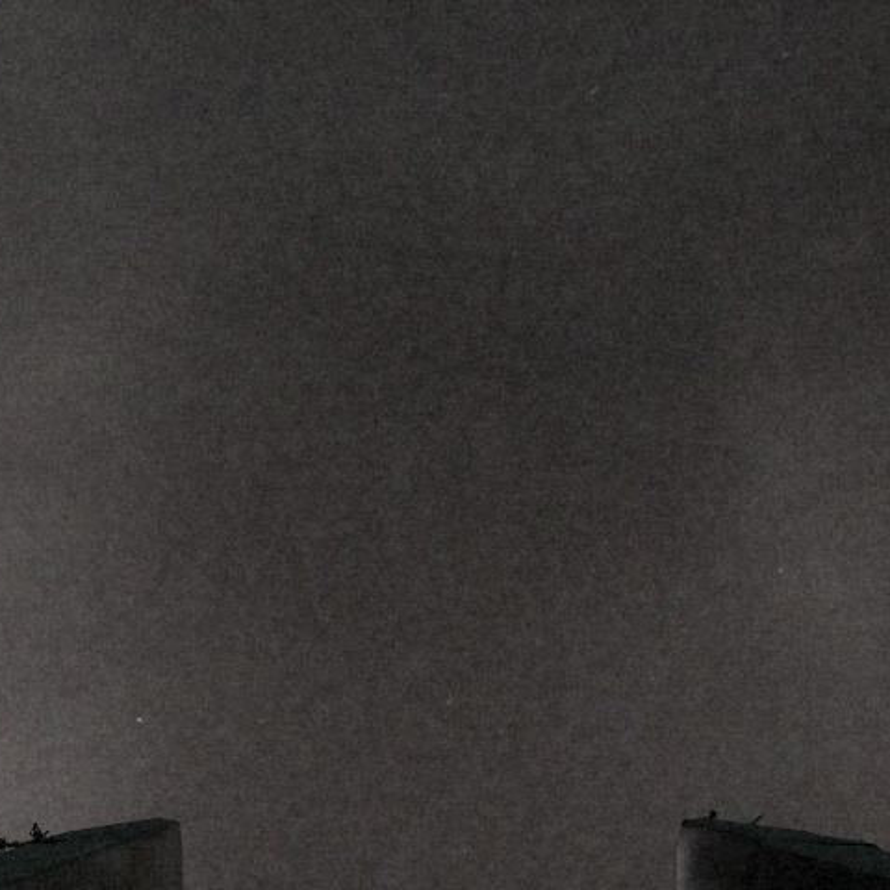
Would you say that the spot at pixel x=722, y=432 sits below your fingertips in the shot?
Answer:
no
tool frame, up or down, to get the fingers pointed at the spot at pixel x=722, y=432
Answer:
up
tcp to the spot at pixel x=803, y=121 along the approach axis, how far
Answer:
roughly 0.100 meters
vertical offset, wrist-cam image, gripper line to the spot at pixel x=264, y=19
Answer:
0.123 meters up
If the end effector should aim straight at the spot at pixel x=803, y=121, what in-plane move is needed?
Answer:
0.079 meters to the right, 0.103 meters up
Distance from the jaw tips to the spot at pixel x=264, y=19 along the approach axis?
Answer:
roughly 0.099 meters
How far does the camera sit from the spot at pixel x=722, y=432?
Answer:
roughly 0.252 meters
